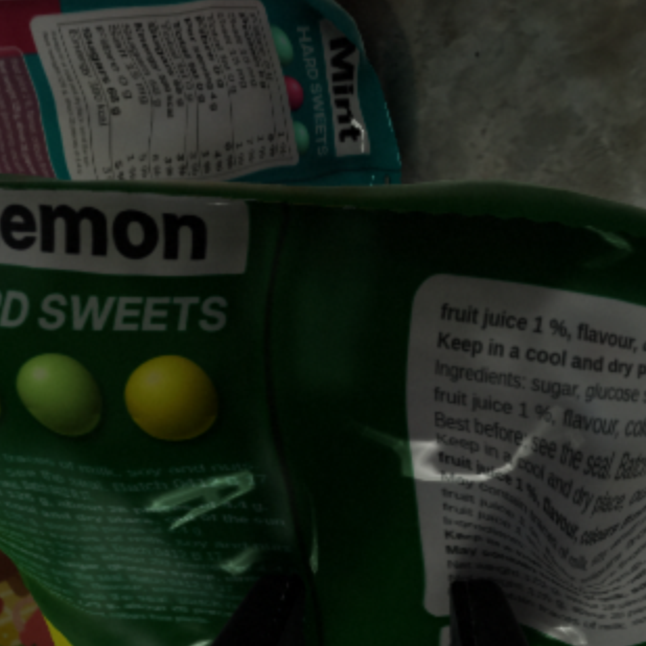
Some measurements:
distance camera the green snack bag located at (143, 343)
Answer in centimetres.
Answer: 6.9 cm
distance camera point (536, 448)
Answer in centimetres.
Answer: 6.5 cm
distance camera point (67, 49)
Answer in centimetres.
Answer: 16.3 cm
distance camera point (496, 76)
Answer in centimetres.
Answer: 17.3 cm
